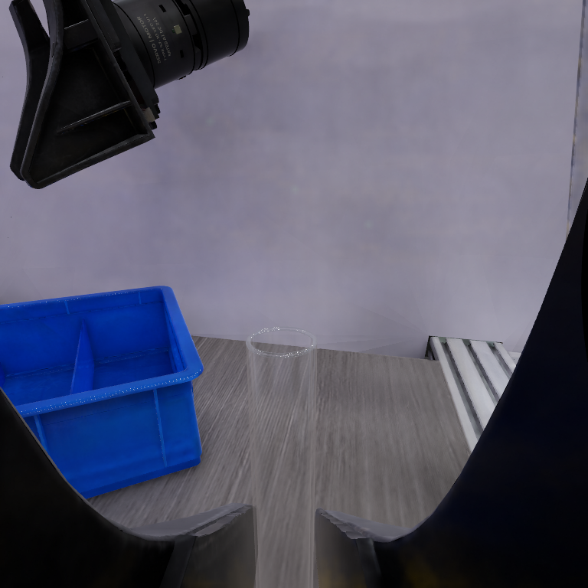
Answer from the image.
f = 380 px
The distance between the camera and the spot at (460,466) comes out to 306 mm.
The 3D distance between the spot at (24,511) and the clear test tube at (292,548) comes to 83 mm.
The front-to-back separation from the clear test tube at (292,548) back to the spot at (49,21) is 127 mm.
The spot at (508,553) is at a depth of 19 mm.
